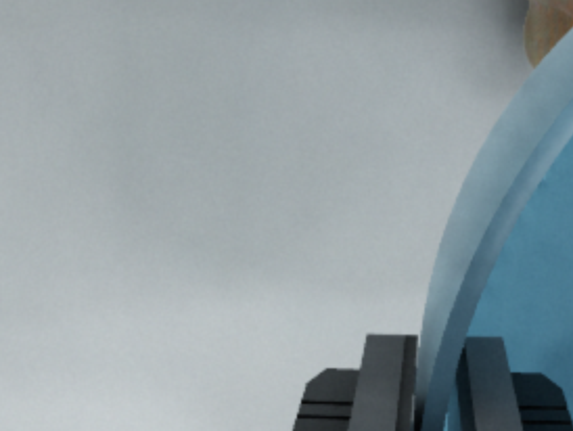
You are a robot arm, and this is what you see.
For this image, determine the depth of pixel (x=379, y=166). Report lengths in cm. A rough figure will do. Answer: 28
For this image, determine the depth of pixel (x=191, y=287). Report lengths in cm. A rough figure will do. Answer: 29
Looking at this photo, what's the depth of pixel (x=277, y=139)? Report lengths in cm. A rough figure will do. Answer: 28
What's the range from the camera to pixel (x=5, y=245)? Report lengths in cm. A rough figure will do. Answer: 28
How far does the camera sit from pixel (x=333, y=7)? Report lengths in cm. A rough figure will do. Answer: 27
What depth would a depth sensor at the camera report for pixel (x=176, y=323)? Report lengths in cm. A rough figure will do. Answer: 29
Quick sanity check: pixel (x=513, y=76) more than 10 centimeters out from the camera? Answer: yes
